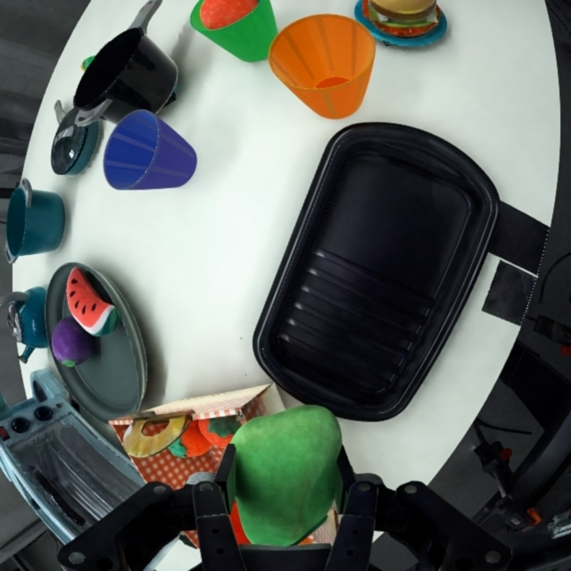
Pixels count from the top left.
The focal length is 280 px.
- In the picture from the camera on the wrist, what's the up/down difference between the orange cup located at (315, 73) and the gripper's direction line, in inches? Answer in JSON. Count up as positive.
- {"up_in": 11.6}
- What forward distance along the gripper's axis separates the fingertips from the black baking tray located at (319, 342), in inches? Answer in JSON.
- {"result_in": 4.8}
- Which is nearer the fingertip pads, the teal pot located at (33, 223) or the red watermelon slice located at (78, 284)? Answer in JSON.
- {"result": "red watermelon slice"}
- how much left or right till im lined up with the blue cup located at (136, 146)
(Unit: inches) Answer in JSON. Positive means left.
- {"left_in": 6.2}
